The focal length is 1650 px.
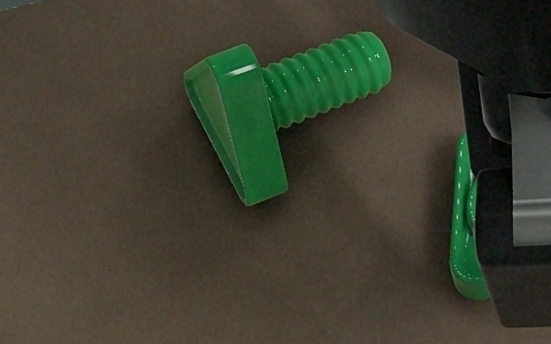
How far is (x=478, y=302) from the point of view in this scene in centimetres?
48.3

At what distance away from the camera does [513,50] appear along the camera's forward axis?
331 mm

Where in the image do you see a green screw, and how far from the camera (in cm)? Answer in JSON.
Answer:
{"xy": [214, 90], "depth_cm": 49.6}

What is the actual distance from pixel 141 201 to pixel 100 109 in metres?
0.037

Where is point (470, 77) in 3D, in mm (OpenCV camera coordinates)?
(44, -21, 374)

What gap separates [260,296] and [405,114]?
73mm

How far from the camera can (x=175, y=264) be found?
1.660ft

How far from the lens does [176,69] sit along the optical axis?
1.757ft

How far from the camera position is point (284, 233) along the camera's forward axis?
1.653 feet

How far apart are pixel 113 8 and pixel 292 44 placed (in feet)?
0.209

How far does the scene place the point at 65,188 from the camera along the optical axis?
52.4 cm

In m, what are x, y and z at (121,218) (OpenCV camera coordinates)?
(-0.048, 0.014, 0.516)

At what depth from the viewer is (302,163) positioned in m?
0.513

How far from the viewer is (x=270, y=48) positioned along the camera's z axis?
1.749 feet
